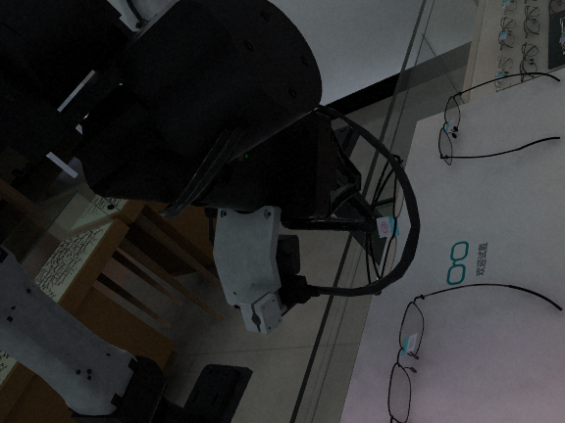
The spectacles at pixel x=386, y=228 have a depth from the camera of 473 mm.
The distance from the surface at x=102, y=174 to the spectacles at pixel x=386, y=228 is 282 mm.
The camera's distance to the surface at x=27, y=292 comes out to 461 mm.
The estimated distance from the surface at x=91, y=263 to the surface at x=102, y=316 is 214 mm.
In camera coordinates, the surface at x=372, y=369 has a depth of 531 mm.
